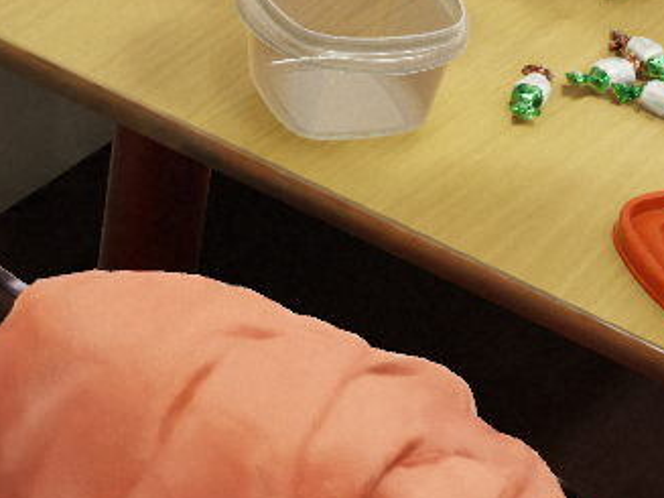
The 3D distance between pixel (463, 222) and the clear plastic container seen at (384, 51) comes to 0.1 m.
The estimated depth of pixel (250, 446) from the camera is 1.3 m.
distance from pixel (250, 446) to pixel (644, 188) is roughly 0.4 m
